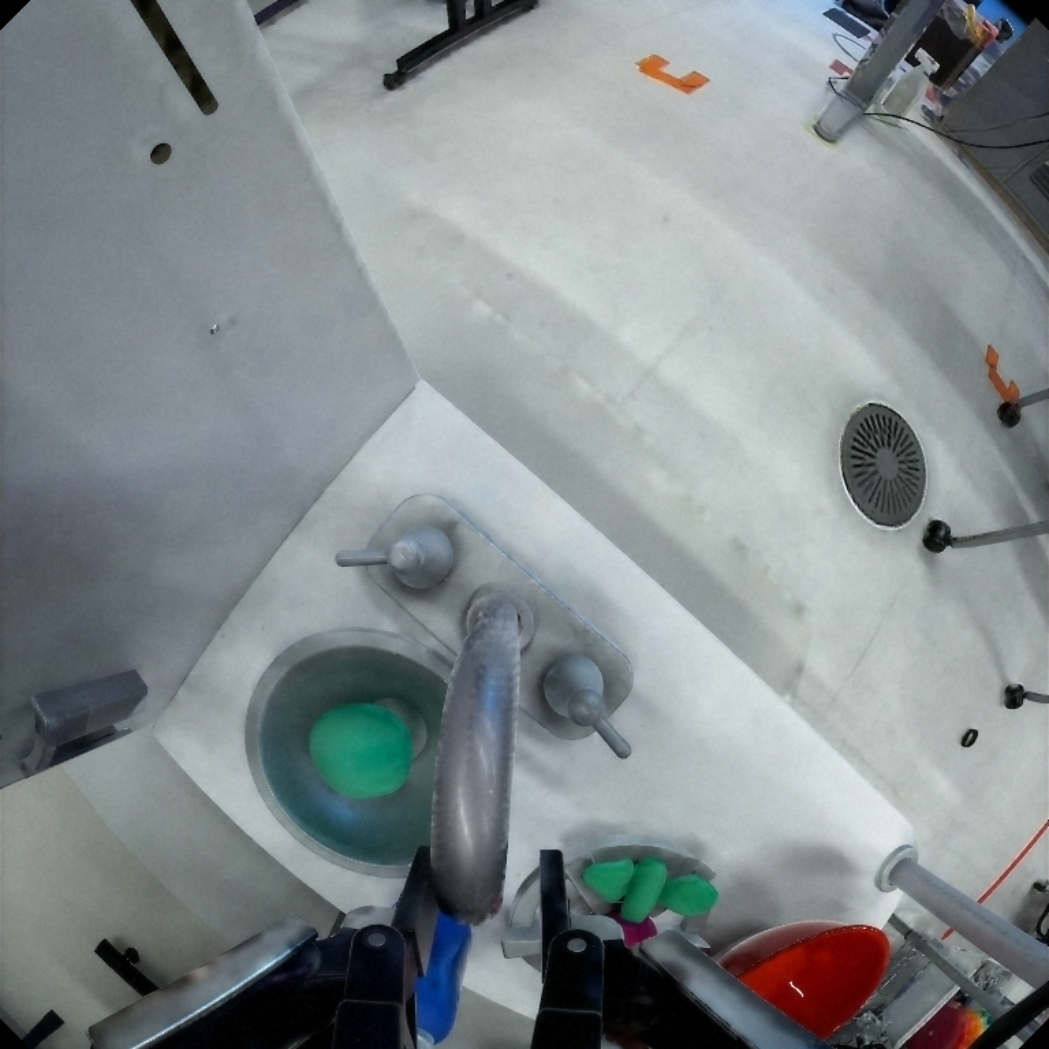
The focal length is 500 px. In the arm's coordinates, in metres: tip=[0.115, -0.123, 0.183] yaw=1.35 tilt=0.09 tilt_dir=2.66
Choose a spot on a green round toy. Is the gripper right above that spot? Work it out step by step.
Green round toy: pixel (343, 757)
Spot straight below the gripper: (500, 730)
Offset right in the image ≈ -0.094 m
Offset up in the image ≈ -0.025 m
Image right, in the arm's axes = (cos(yaw), sin(yaw)) = (cos(1.35), sin(1.35)) = (0.219, 0.976)
Image up, in the arm's axes = (-sin(yaw), cos(yaw)) = (-0.976, 0.219)
Move = offset right * image right + offset up * image up = -0.094 * (0.219, 0.976) + (-0.025) * (-0.976, 0.219) = (0.004, -0.097) m
Goal = tip + move = (0.115, -0.123) + (0.004, -0.097) = (0.119, -0.220) m
Distance to move = sqrt(0.004^2 + (-0.097)^2) = 0.097 m
Lined up (within 0.02 m)? 0.097 >= 0.02, so no
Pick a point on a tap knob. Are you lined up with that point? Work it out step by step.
Tap knob: pixel (420, 552)
Spot straight below the gripper: (500, 730)
Offset right in the image ≈ -0.030 m
Offset up in the image ≈ 0.098 m
Image right, in the arm's axes = (cos(yaw), sin(yaw)) = (cos(1.35), sin(1.35)) = (0.219, 0.976)
Image up, in the arm's axes = (-sin(yaw), cos(yaw)) = (-0.976, 0.219)
Move = offset right * image right + offset up * image up = -0.030 * (0.219, 0.976) + 0.098 * (-0.976, 0.219) = (-0.102, -0.008) m
Goal = tip + move = (0.115, -0.123) + (-0.102, -0.008) = (0.013, -0.131) m
Distance to move = sqrt((-0.102)^2 + (-0.008)^2) = 0.102 m
Lined up (within 0.02 m)? 0.102 >= 0.02, so no
